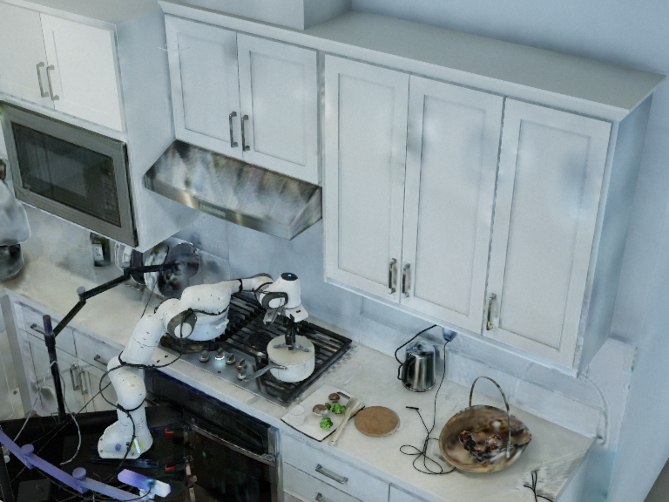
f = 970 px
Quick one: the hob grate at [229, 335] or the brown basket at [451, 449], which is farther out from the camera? The hob grate
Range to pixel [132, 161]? About 3.95 m
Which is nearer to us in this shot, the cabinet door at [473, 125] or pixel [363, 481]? The cabinet door at [473, 125]
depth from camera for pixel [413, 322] About 4.22 m
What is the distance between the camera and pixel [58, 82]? About 3.97 m
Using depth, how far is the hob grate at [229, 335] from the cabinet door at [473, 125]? About 1.74 m
